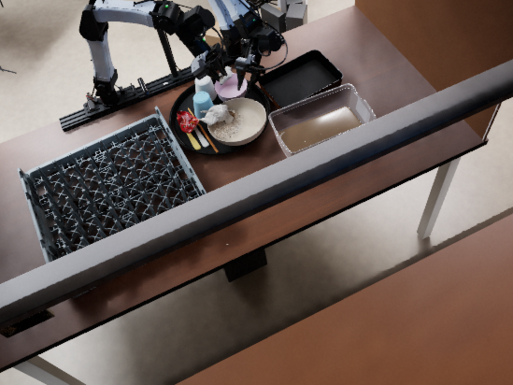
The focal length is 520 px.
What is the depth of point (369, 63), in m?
1.935
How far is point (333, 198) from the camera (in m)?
1.616
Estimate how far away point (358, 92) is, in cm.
185.8
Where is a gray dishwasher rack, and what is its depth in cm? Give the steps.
Location: (51, 167)
Edge pixels: (31, 215), (182, 149)
Span in the image = √((182 − 31)² + (215 − 149)²) = 165 px
Actual span ≈ 50.3 cm
Depth = focal length × actual span / span in the image = 520 × 50.3 / 165 = 158.5 cm
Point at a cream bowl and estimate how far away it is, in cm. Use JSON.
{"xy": [249, 112], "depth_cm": 182.8}
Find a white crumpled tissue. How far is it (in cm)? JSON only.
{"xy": [223, 114], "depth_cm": 177.0}
